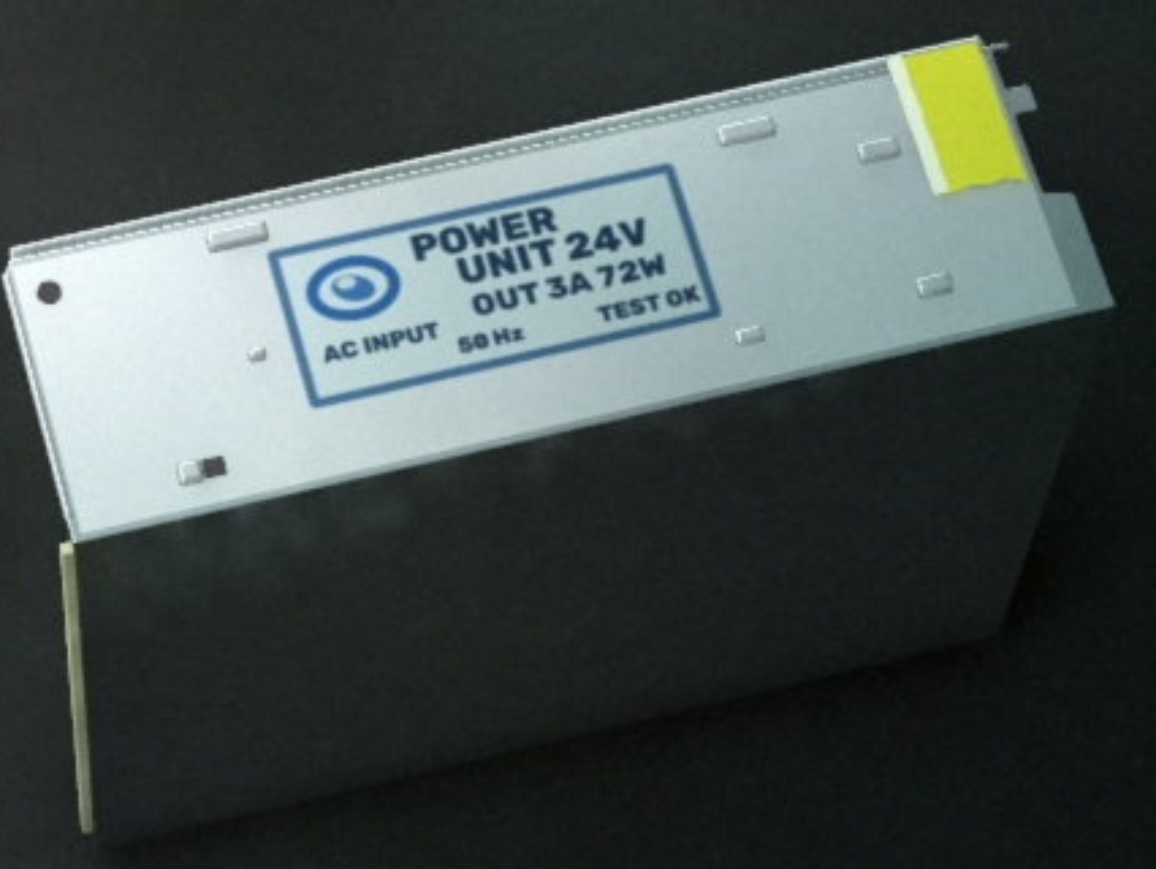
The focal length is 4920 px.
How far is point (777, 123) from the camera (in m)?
0.588
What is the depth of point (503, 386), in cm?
57.2
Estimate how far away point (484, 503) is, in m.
0.582
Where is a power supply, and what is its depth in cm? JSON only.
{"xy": [318, 530], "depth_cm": 57.6}
